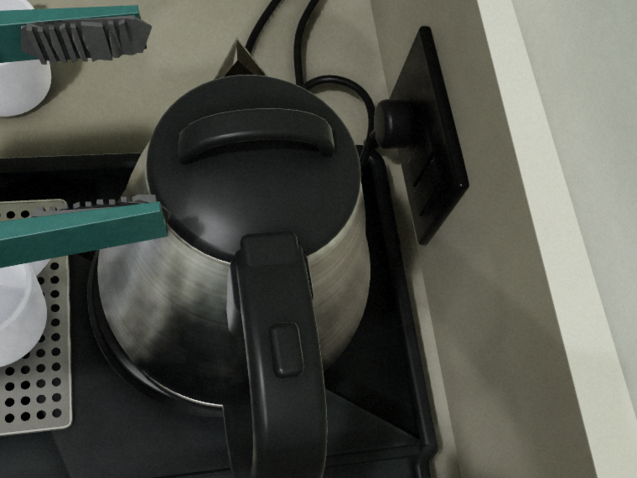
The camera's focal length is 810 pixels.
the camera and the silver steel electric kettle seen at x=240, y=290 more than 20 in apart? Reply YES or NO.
NO
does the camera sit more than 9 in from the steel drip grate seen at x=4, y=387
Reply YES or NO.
YES
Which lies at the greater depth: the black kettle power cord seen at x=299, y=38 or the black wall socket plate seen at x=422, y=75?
the black kettle power cord
